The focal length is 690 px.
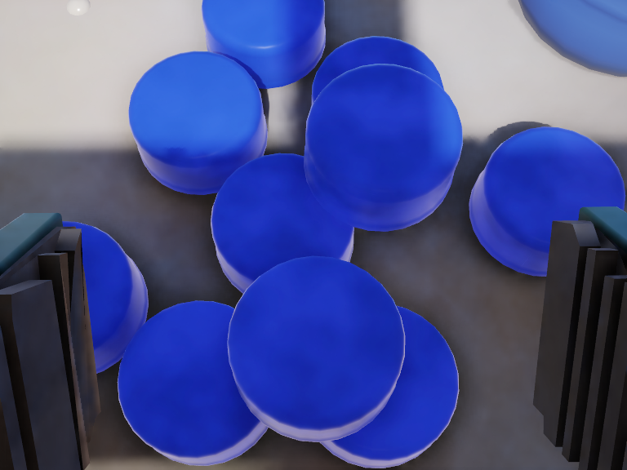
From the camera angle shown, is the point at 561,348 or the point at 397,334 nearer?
the point at 561,348

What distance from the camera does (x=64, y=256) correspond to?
0.212ft

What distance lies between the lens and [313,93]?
0.480 feet

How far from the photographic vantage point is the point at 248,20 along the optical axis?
15.4cm

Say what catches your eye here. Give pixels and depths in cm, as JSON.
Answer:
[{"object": "blue bottle cap", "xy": [332, 353], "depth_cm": 10.7}]

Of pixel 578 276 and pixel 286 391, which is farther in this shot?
pixel 286 391

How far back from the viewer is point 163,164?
0.14m

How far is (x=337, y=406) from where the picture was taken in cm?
10.4

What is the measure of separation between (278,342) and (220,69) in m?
0.07

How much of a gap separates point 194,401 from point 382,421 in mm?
33

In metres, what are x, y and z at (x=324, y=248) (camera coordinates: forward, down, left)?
(0.132, 0.003, -0.002)

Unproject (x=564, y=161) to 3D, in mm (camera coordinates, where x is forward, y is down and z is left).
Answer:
(139, -15, -50)

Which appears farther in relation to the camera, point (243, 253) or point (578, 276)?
point (243, 253)

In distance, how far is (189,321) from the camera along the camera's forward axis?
12.6cm

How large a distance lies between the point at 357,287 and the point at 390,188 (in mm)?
19

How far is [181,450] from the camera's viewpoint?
11.8 centimetres

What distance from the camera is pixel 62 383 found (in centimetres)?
6.4
